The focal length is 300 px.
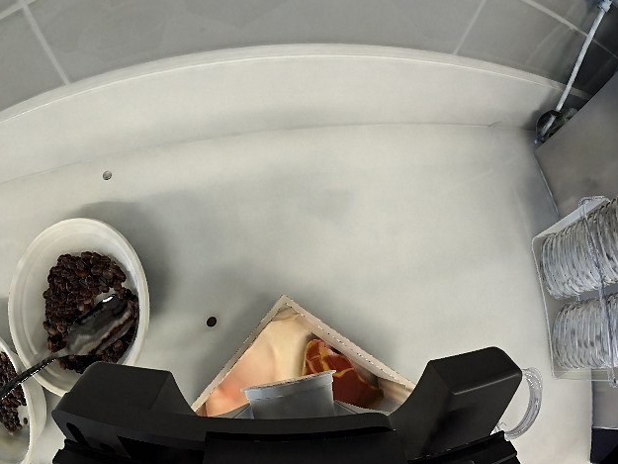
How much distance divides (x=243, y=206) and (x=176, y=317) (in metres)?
0.12

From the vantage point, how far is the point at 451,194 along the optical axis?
327 mm

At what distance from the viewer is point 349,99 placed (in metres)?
0.29

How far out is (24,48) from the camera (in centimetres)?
13.4

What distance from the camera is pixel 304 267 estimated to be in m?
0.28

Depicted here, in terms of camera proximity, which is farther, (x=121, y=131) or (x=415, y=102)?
(x=415, y=102)

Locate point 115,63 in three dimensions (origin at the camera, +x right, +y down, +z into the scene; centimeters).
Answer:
(-16.9, -15.0, 19.5)

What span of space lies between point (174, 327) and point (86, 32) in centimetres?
27.0

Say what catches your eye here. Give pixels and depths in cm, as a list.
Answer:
- coffee beans [100,260]: 22.7 cm
- spoon [95,337]: 20.3 cm
- clear tray [568,309]: 25.4 cm

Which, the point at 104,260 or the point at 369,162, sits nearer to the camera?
the point at 104,260

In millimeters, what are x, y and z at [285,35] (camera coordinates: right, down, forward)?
(-17, -172, 221)

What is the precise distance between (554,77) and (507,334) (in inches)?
14.64

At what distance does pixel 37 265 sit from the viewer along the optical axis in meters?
0.19

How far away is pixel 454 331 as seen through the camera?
272mm

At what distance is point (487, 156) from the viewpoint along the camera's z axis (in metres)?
0.36

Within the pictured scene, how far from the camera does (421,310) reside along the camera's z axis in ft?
0.91

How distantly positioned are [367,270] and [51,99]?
34.9 centimetres

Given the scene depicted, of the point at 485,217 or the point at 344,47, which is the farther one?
the point at 485,217
